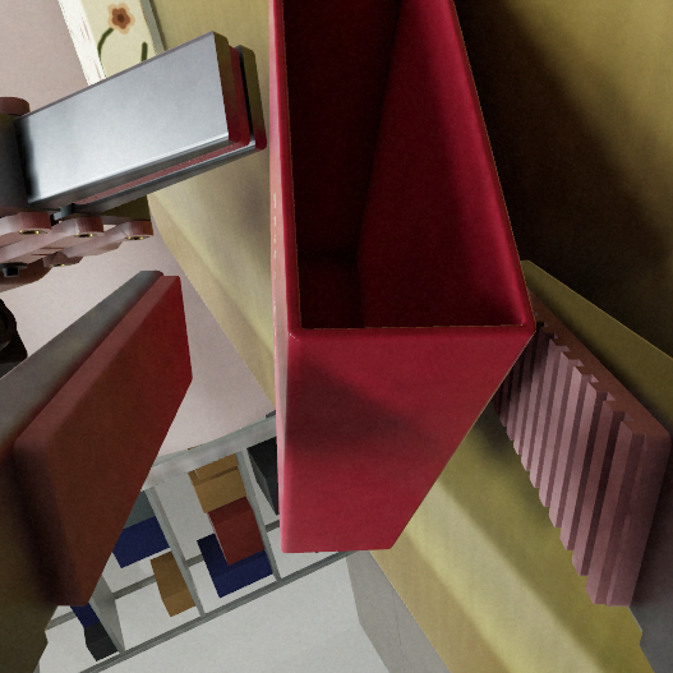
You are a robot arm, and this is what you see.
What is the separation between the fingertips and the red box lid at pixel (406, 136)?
Approximately 1.4 in.
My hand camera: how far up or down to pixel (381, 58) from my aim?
1.6 in up.
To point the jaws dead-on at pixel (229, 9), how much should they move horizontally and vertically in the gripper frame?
1.3 in to the left / 2.3 in up.
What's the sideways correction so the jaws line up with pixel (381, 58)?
0.3 in to the right.
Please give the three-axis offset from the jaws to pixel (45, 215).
2.8 in to the left / 0.3 in up / 2.2 in forward.
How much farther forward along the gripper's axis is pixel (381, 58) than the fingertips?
Approximately 1.3 in.
